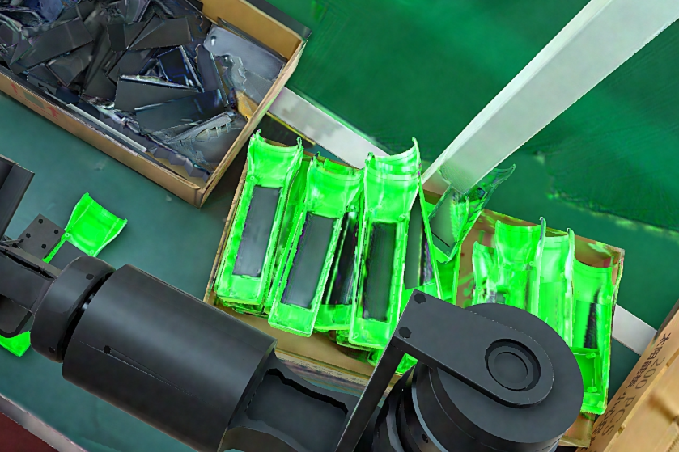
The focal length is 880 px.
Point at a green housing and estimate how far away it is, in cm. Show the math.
Pixel: (89, 226)
Opposite edges: (65, 227), (100, 250)
Span in pixels = √((100 − 65)² + (250 − 227)²) = 42 px
Actual span ≈ 4.3 cm
Depth = focal length × actual span ÷ span in pixels = 880 × 4.3 ÷ 42 = 90.1 cm
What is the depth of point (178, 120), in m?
0.947
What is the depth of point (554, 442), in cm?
36.3
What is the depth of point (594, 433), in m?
0.911
